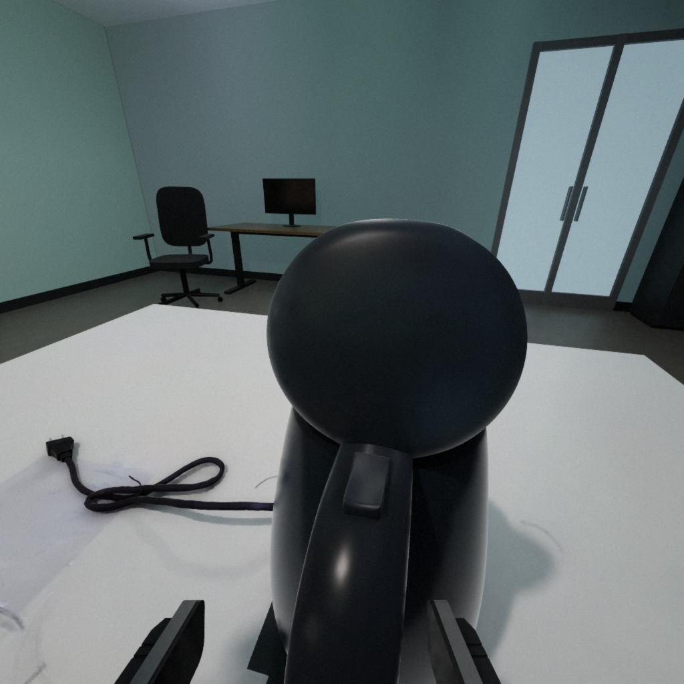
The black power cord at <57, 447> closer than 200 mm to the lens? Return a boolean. false
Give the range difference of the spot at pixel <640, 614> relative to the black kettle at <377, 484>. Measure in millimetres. 149
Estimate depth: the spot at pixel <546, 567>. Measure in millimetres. 304
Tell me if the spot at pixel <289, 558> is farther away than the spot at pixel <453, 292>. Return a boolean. true
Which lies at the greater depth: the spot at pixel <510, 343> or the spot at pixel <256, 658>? spot at pixel <256, 658>
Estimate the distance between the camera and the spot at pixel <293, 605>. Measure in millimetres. 186
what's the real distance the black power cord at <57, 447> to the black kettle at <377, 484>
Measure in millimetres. 491
